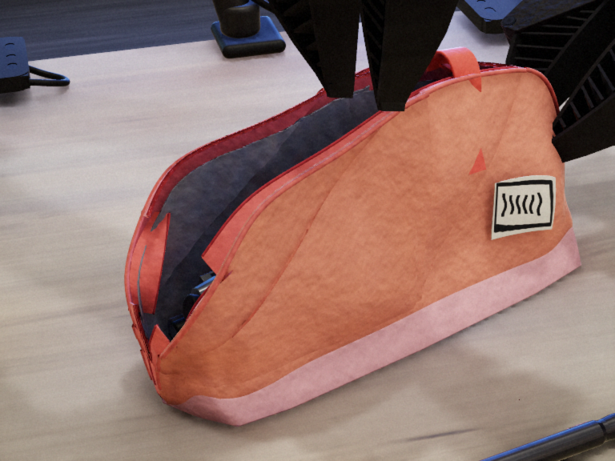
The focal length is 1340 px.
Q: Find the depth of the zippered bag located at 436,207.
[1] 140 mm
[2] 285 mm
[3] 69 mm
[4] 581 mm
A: 4
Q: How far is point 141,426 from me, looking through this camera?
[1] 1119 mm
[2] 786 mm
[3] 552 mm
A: 3
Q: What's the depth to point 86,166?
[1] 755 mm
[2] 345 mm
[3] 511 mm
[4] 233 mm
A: 1
